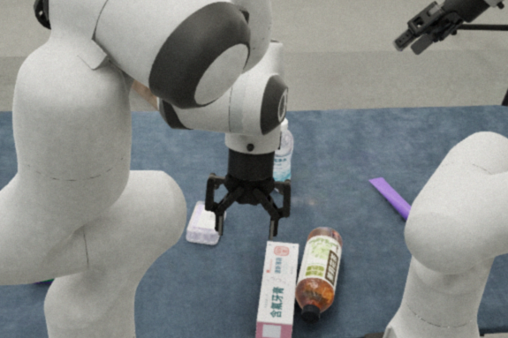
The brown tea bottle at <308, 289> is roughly 7 centimetres across.
